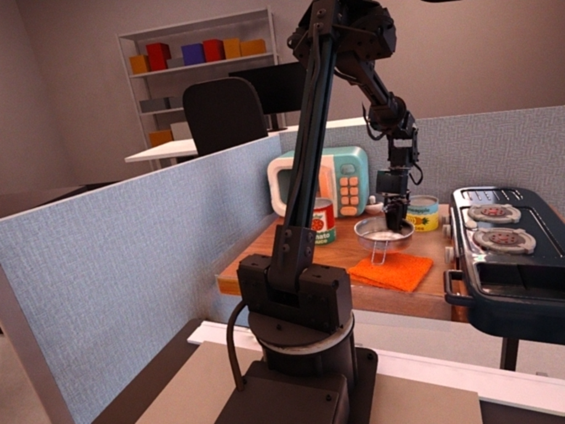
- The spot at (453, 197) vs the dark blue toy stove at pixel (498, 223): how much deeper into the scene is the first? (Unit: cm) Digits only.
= 13.4
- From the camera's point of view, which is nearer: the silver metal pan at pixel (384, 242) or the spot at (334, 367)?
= spot at (334, 367)
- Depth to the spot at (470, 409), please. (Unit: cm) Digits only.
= 31.2
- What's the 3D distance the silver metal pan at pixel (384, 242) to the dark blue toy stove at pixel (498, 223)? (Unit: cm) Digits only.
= 21.2
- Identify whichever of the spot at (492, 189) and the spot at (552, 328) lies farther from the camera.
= spot at (492, 189)
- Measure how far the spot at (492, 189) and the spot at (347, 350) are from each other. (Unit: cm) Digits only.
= 60.3
